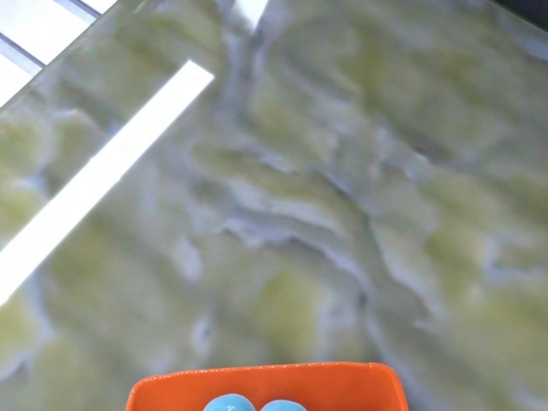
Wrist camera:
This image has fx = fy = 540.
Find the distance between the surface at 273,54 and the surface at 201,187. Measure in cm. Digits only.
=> 8.0
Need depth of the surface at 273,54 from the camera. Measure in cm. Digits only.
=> 27.1
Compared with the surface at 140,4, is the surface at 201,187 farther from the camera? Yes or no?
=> No.
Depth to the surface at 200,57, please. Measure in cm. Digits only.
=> 26.9
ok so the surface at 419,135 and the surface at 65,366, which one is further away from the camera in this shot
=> surface at 419,135
